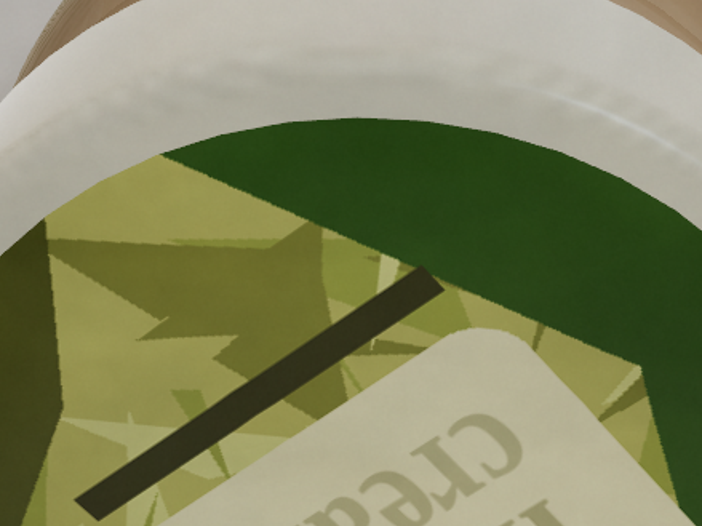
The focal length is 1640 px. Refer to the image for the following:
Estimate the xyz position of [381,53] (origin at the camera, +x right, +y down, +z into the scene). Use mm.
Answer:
(2, -16, 126)

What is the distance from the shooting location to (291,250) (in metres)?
0.135

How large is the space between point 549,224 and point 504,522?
0.031m

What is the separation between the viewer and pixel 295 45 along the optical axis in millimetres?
127

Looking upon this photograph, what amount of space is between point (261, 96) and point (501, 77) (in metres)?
0.019

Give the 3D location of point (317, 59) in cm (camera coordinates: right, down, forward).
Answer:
(-0.3, -1.6, 12.7)

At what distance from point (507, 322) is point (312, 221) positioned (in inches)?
0.73

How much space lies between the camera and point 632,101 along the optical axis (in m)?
0.128

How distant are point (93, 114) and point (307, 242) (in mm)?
20

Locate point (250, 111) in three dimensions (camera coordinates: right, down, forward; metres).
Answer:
(-0.008, -0.012, 0.129)

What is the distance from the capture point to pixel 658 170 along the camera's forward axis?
0.423ft

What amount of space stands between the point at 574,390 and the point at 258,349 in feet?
0.089

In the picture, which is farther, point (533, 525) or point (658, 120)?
point (533, 525)

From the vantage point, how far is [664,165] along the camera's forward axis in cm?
12.9

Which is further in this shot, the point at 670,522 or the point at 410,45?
the point at 670,522

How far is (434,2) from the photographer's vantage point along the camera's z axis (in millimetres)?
133

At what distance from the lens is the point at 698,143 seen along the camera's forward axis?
129 millimetres

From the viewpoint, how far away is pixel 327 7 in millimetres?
132

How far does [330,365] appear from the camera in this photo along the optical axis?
14.1 cm
